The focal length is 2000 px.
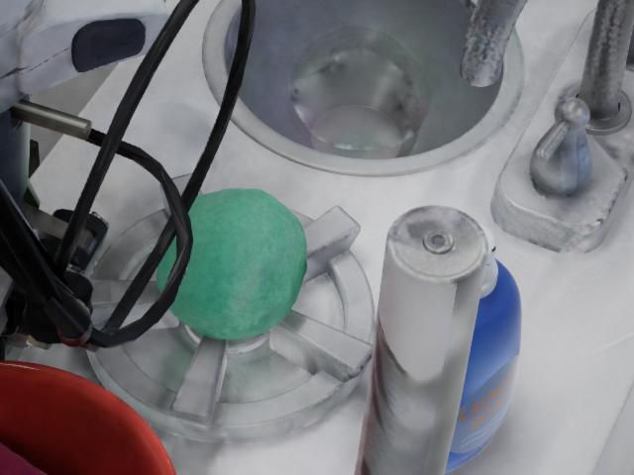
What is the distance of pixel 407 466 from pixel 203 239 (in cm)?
32.9

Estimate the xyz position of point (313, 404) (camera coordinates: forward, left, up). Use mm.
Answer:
(874, 2, -73)

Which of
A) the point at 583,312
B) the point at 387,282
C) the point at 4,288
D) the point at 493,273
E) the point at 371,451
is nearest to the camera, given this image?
the point at 387,282

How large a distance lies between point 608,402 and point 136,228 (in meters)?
0.231

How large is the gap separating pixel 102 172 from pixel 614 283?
0.354 m

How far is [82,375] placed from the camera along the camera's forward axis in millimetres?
892

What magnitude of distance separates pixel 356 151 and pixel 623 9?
200 mm

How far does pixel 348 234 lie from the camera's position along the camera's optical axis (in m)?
0.921

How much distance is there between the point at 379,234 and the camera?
0.953 metres

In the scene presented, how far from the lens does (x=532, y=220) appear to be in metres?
0.944

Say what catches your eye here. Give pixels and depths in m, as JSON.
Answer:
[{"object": "toy tap knob", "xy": [565, 142], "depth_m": 0.929}]

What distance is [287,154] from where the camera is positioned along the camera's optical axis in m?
0.980

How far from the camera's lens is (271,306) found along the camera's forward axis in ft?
2.823

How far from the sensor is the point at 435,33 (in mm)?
1084

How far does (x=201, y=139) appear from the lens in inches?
38.83

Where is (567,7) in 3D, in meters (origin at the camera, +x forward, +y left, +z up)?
(1.060, -0.132, 0.122)

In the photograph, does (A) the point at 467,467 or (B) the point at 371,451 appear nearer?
(B) the point at 371,451
